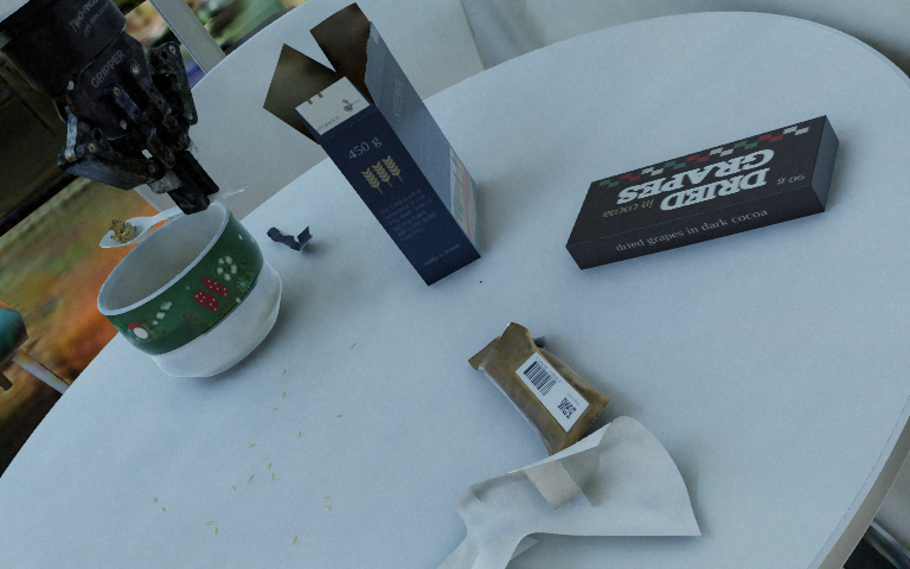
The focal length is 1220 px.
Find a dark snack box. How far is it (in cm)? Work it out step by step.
Location: (762, 166)
Edges: (570, 236), (835, 160)
Span in the image = √((835 - 570)² + (236 - 160)²) = 276 px
Real span ≈ 15.8 cm
Distance = focal length · real span / span in the image = 1220 · 15.8 / 276 = 69.8 cm
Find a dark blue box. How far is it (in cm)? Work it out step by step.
Location: (390, 176)
Edges: (315, 60), (451, 273)
Span in the image = √((451 - 315)² + (273 - 60)²) = 253 px
Real span ≈ 17.8 cm
Distance = focal length · real span / span in the image = 1220 · 17.8 / 253 = 85.8 cm
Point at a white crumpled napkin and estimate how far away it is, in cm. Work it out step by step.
Location: (633, 470)
Edges: (457, 510), (678, 472)
Span in the image = √((678 - 457)² + (510 - 472)²) = 224 px
Real span ≈ 11.0 cm
Distance = focal length · real span / span in the image = 1220 · 11.0 / 224 = 59.9 cm
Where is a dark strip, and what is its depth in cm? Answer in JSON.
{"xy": [275, 235], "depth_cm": 104.2}
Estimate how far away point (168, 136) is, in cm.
82.3
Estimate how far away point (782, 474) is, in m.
0.527
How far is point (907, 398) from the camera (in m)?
0.520
